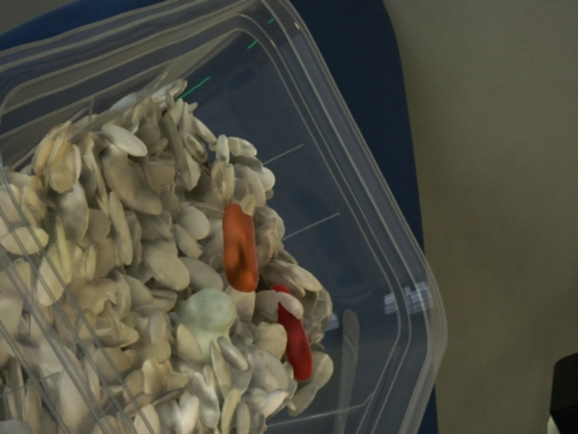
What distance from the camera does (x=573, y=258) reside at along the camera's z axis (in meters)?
0.839

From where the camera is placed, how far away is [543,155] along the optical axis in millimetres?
782

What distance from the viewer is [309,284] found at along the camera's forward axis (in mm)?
307

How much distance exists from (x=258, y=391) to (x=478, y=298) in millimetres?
643

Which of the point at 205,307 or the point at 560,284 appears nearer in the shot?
the point at 205,307

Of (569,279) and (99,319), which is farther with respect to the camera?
(569,279)

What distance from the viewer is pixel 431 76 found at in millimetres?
752

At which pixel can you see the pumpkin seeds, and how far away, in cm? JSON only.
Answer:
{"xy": [135, 311], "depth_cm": 24.9}

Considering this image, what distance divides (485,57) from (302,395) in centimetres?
50.1

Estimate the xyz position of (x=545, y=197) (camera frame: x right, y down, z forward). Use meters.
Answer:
(0.209, -0.016, 0.805)

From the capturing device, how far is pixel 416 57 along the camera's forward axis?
744 millimetres

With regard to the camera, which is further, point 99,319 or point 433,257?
point 433,257

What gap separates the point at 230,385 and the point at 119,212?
5.2 cm

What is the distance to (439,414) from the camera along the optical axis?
970 millimetres

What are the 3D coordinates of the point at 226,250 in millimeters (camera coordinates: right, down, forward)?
(-18, 10, 282)

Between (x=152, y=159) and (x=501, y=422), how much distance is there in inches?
30.41

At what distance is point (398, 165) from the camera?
0.593 metres

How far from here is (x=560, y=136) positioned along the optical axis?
771mm
